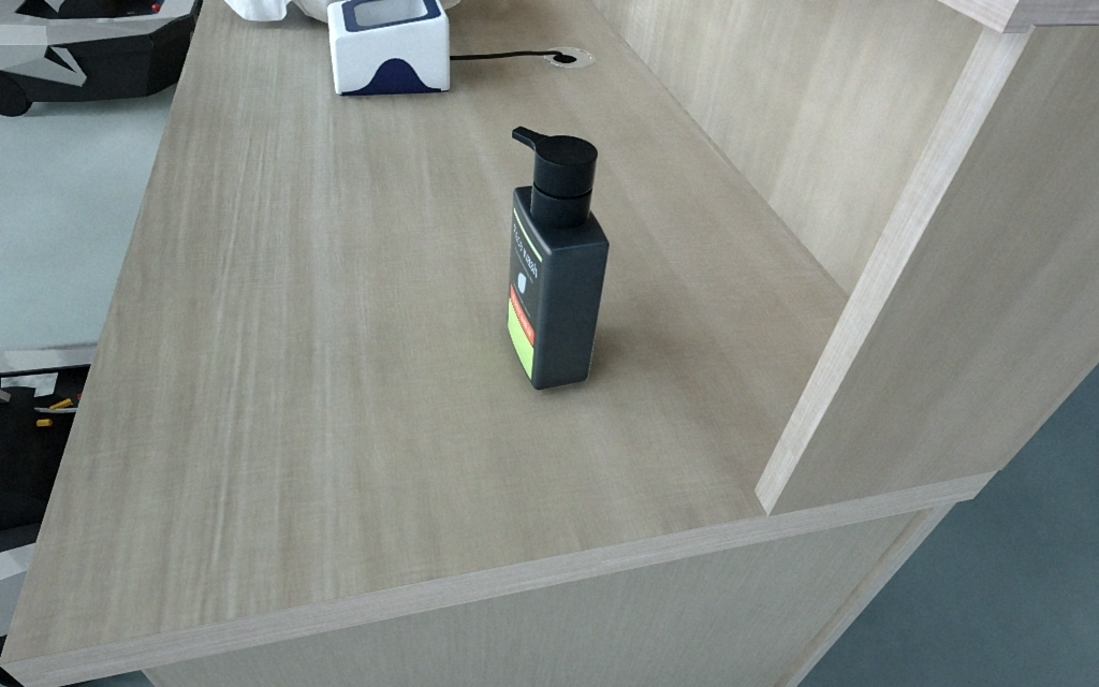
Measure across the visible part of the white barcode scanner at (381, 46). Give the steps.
Real size: about 10.8 cm
Edges: (330, 48), (448, 44)
Apparent size = sqrt((448 - 330)^2 + (48 - 44)^2) = 118 px
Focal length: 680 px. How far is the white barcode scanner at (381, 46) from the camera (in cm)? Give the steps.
Distance = focal length * real size / apparent size = 680 * 10.8 / 118 = 62.2 cm
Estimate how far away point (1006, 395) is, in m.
0.322
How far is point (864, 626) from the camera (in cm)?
108.8
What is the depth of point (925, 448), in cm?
33.8
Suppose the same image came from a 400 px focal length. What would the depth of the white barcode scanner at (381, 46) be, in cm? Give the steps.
Distance = focal length * real size / apparent size = 400 * 10.8 / 118 = 36.6 cm
